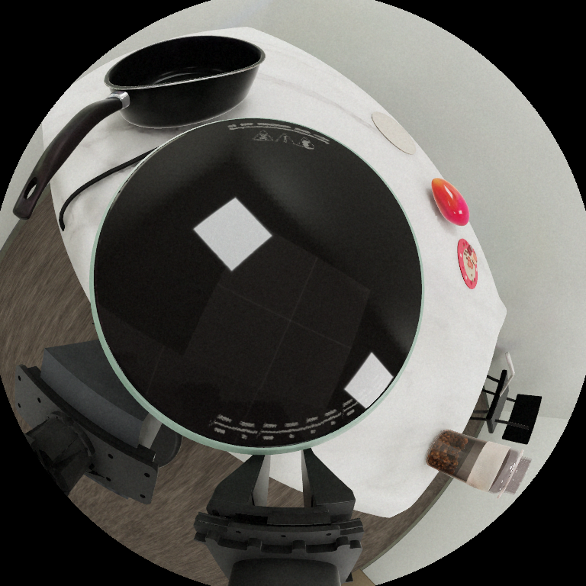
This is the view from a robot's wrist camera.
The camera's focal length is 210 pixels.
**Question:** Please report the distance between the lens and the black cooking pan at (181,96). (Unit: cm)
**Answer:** 12.1 cm.

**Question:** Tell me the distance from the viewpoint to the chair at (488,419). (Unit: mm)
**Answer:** 935 mm.

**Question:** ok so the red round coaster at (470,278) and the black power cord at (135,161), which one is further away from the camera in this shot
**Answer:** The red round coaster.

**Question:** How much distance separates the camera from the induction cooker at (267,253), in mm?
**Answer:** 118 mm.

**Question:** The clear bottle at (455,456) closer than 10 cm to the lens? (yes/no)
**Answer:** No.

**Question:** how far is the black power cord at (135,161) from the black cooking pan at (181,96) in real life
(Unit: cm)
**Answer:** 8.4 cm.

